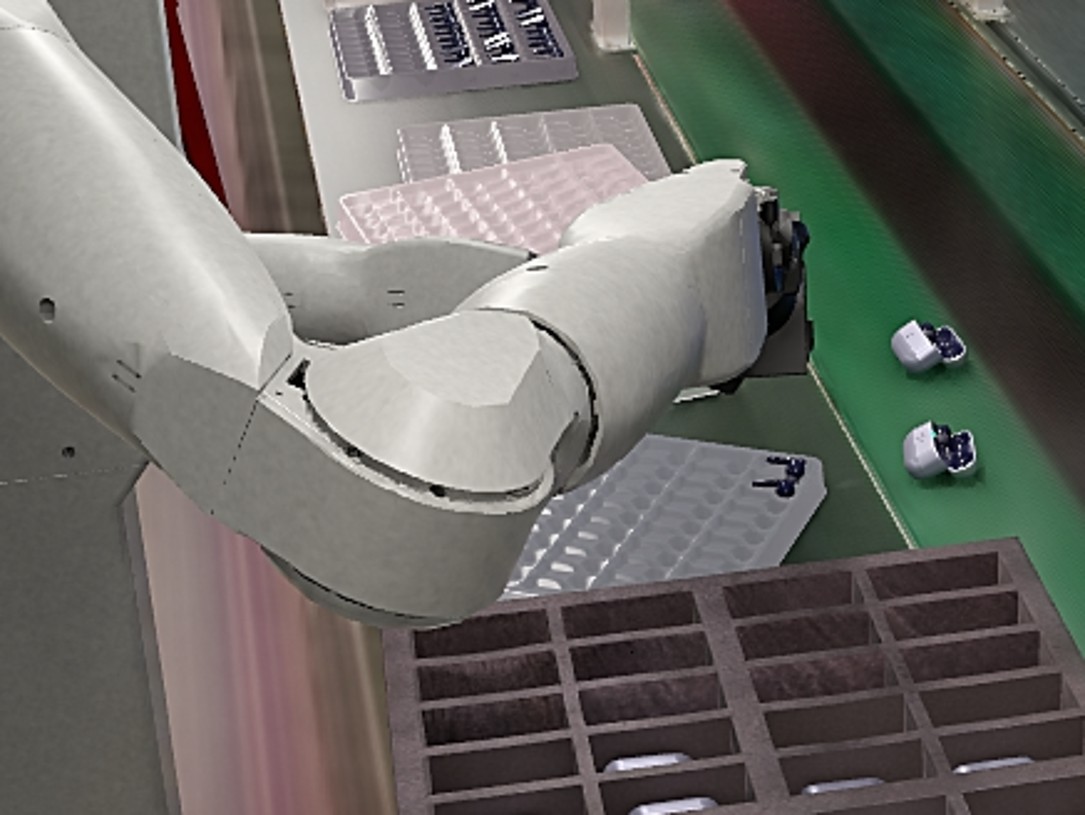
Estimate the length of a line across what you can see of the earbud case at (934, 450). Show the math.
Real span ≈ 5.7 cm
Edge pixels: (903, 450), (975, 450)
Apparent span = 975 - 903 = 72 px
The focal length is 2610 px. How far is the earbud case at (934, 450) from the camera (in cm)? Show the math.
Distance from the camera = focal length · real span / apparent span = 2610 · 5.7 / 72 = 206.6 cm
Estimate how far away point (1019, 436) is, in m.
2.112
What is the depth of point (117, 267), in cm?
108.8
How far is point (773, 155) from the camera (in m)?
2.675
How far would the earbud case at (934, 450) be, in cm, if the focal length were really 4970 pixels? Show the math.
Distance from the camera = focal length · real span / apparent span = 4970 · 5.7 / 72 = 393.5 cm
